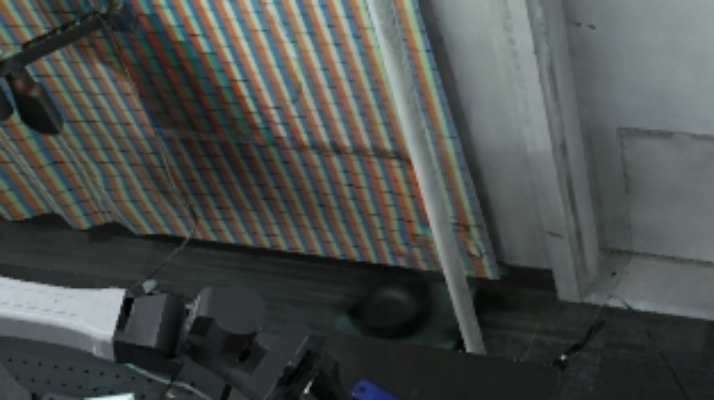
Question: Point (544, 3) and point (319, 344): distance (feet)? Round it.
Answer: 4

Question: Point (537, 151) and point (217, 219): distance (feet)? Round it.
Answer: 3

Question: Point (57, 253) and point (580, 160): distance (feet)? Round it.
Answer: 5

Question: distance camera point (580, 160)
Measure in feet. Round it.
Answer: 8

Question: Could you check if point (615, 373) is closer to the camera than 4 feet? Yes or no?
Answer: no

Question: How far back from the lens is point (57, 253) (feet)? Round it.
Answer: 11

